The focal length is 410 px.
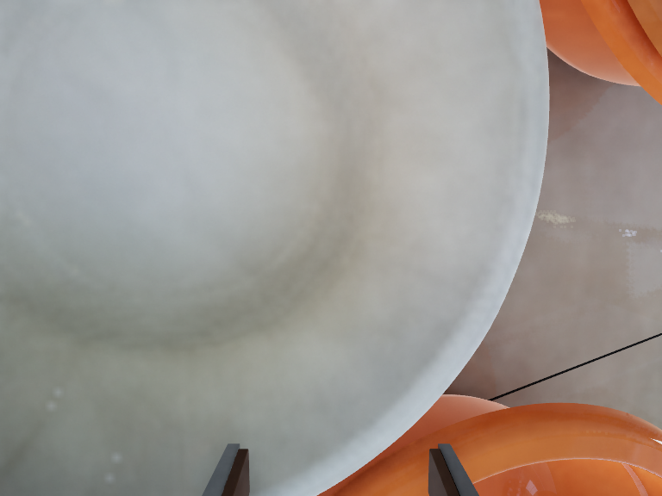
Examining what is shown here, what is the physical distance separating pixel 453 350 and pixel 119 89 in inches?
8.12

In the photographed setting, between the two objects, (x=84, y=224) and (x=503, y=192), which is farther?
(x=84, y=224)

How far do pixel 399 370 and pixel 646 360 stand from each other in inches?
11.70

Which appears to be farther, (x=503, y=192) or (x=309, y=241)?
(x=309, y=241)

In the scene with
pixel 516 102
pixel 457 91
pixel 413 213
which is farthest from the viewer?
pixel 413 213

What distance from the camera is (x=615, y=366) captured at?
1.118 ft

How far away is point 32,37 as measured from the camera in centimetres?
20.2

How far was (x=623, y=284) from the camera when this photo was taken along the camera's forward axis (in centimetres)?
32.6

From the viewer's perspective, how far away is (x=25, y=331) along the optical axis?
0.200 meters

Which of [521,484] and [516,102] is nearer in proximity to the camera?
[516,102]

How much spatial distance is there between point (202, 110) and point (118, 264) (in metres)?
0.098

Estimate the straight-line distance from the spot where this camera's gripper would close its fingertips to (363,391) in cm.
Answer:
5.1

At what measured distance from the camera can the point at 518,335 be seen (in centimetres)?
31.1

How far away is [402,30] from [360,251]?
0.366 ft

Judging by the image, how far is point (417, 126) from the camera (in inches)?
7.96

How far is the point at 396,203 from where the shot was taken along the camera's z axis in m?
0.219

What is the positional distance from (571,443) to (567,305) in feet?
0.534

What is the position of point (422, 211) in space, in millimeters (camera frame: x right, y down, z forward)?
(44, -18, 201)

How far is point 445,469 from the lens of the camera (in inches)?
4.63

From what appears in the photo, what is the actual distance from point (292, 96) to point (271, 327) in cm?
13.3

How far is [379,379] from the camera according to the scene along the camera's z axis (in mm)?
177

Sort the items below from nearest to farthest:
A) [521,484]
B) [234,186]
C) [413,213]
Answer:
[413,213] < [234,186] < [521,484]

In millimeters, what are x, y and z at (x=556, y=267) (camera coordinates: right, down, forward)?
(167, 14, 308)

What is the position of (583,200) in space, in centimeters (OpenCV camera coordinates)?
(18.4, -3.5, 30.2)

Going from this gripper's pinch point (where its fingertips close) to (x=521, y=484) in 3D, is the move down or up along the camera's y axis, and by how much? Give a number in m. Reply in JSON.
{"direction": "down", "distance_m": 0.118}

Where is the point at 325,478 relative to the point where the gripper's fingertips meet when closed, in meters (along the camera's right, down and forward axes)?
(-0.005, 0.020, 0.031)

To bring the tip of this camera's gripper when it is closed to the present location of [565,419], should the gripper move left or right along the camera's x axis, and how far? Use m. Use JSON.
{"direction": "right", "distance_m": 0.100}
